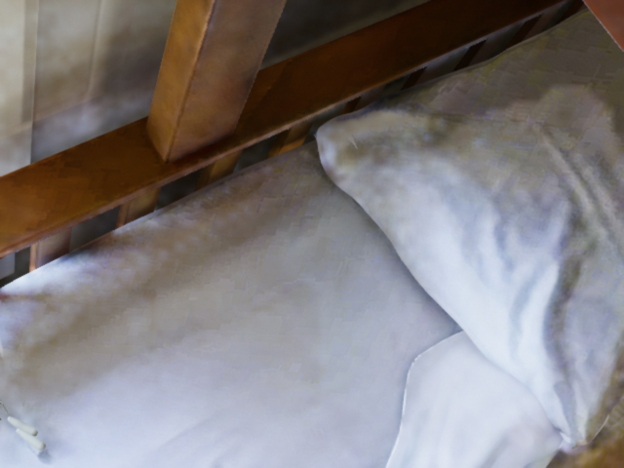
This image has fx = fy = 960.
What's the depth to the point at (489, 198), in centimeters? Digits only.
96.0
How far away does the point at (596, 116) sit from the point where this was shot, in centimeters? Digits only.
101.4
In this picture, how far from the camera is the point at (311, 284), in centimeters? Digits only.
101.4
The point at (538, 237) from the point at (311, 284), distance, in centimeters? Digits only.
23.8
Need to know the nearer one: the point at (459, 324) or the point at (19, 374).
point at (19, 374)
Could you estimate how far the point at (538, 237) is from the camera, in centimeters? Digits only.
95.2
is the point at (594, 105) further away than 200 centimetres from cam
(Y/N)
N
